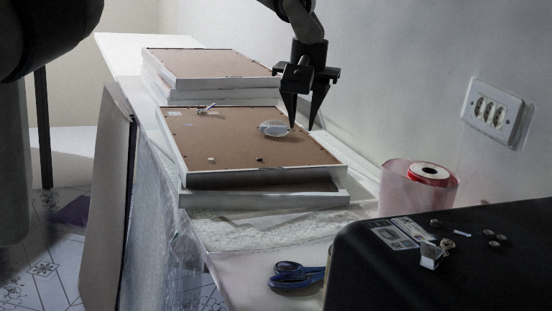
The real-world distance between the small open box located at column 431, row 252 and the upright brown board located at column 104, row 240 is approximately 139.6cm.
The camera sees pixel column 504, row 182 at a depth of 86.1cm.
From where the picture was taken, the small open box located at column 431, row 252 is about 48.7cm away.
